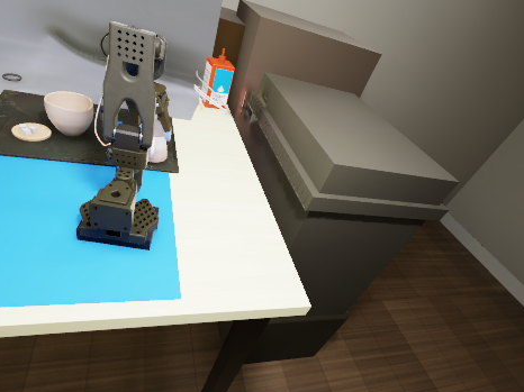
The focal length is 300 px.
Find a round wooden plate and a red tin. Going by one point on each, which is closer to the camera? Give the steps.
Round wooden plate: pixel (37, 136), depth ≈ 57.3 cm
Red tin: pixel (223, 67), depth ≈ 85.1 cm
Compare the depths: 57.3 < 85.1
Answer: round wooden plate
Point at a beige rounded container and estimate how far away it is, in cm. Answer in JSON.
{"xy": [70, 107], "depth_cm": 61.8}
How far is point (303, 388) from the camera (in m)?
1.126
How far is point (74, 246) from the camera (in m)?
0.424
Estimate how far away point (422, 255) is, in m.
1.996
